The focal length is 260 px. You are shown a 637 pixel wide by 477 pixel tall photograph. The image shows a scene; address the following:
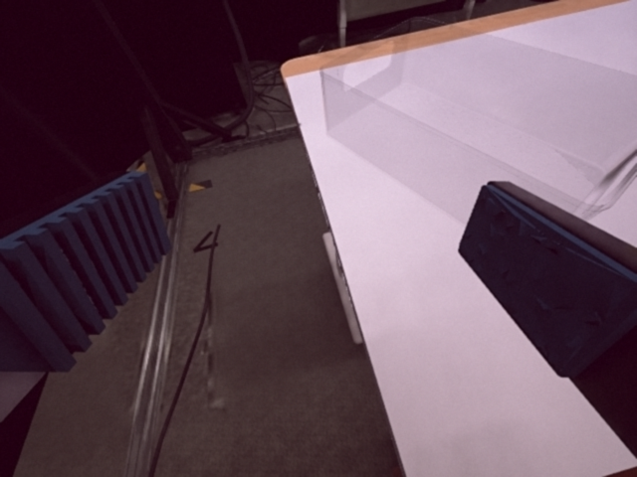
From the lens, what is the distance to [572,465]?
14.8 centimetres

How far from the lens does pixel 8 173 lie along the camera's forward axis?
75.1 cm

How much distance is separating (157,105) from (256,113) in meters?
0.54

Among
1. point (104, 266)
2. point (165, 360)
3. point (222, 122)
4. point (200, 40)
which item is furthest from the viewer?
point (222, 122)

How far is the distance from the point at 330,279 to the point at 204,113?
113.5cm

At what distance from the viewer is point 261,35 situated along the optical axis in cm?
155.4

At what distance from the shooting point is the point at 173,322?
855 mm

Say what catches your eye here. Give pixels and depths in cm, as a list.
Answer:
- clear plastic bin (567, 150): 26.7 cm

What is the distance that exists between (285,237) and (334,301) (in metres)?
0.31

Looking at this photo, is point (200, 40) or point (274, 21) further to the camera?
point (274, 21)

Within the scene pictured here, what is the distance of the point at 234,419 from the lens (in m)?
0.70

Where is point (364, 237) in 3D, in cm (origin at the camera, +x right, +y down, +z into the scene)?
(4.2, -0.1, 24.0)

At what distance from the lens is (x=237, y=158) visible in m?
1.25

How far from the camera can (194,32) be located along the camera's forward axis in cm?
109.7

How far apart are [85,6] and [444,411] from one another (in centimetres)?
121.5

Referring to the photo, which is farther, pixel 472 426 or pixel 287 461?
pixel 287 461

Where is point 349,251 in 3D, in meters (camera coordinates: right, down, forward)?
(0.028, 0.012, 0.233)

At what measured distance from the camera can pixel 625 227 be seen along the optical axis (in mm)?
222
